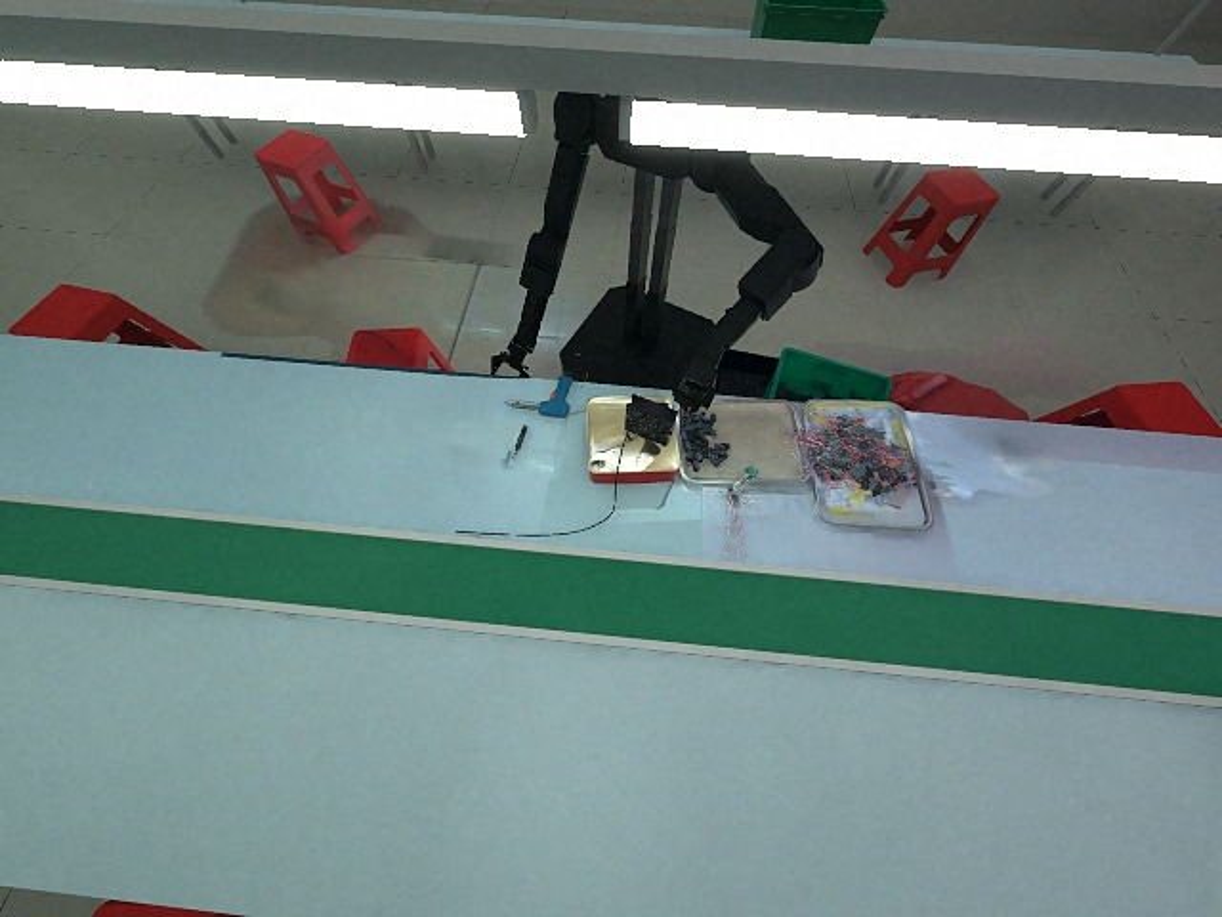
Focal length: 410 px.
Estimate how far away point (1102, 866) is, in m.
0.76
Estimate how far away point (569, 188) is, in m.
1.18
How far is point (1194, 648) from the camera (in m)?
0.92
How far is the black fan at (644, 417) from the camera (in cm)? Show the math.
Physical size: about 12.4 cm
Edge pixels: (626, 410), (673, 429)
Size in pixels = sqrt((673 - 626)^2 + (429 - 410)^2) = 51 px
Distance = focal length * physical size / size in pixels = 410 * 12.4 / 51 = 99.7 cm
